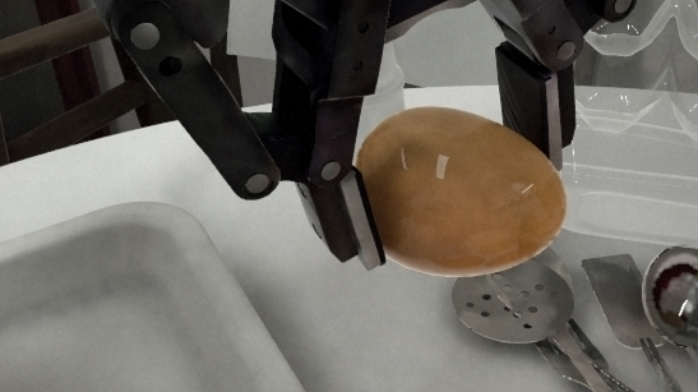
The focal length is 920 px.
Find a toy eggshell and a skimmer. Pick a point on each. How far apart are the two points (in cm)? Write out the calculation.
Toy eggshell: pixel (482, 216), depth: about 24.0 cm
Skimmer: pixel (550, 318), depth: about 34.5 cm
Gap across the image: about 5.4 cm
Depth gap = 34.5 - 24.0 = 10.5 cm
Total distance = sqrt(gap across the image^2 + depth gap^2) = sqrt(5.4^2 + 10.5^2) = 11.8 cm
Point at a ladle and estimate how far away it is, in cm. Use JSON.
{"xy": [679, 312], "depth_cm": 35.0}
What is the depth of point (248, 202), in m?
0.420
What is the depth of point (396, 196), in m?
0.246
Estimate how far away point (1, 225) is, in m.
0.411
